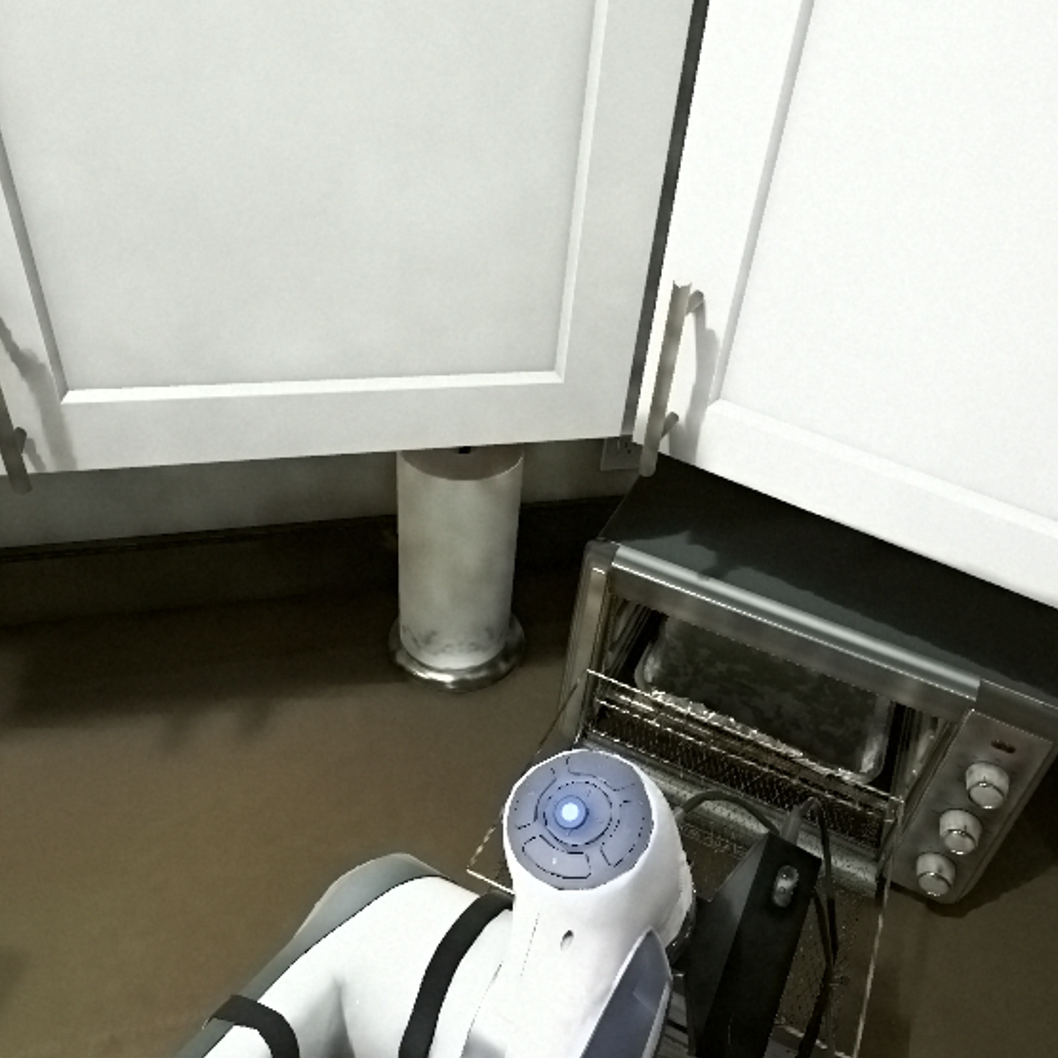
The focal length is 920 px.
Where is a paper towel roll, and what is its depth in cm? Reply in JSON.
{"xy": [460, 506], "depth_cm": 92.6}
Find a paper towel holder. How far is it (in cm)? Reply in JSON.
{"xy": [504, 660], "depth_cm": 110.9}
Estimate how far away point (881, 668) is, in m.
0.818
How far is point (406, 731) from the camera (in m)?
1.033
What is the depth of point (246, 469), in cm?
105.9
